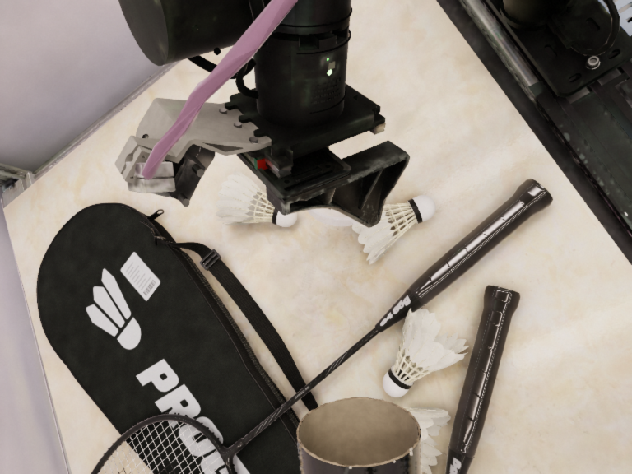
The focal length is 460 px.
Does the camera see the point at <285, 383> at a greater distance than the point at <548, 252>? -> Yes.
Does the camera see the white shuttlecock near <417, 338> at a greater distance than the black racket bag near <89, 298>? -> No.
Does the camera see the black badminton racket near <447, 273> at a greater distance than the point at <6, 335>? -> No.
